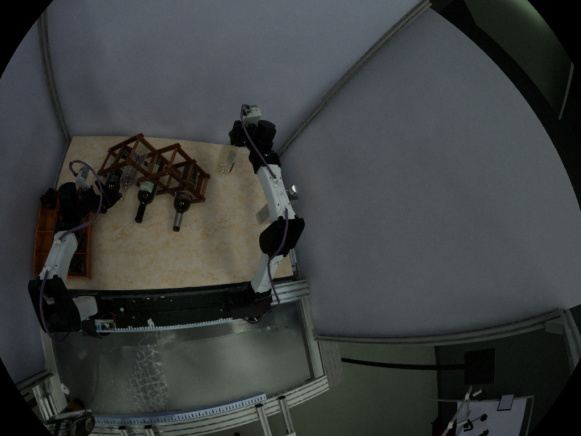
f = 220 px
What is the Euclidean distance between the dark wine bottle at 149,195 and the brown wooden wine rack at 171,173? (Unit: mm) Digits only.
144
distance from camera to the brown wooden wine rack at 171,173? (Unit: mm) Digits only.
679
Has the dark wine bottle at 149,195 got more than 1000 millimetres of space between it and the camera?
No
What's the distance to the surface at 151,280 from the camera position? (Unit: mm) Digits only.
706
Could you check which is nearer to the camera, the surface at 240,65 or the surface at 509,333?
surface at 509,333
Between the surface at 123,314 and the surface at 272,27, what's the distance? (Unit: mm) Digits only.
1130
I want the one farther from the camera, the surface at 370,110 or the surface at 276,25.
surface at 370,110
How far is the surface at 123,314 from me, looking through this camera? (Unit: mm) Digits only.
591
